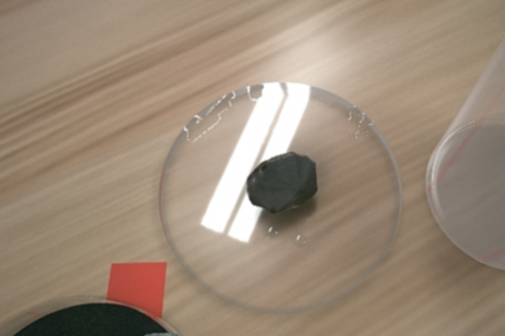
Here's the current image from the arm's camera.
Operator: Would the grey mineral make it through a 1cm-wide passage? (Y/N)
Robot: N
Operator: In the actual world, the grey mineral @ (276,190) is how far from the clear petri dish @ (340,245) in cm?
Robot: around 3.2cm
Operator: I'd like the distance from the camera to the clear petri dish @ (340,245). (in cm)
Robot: around 16.0cm
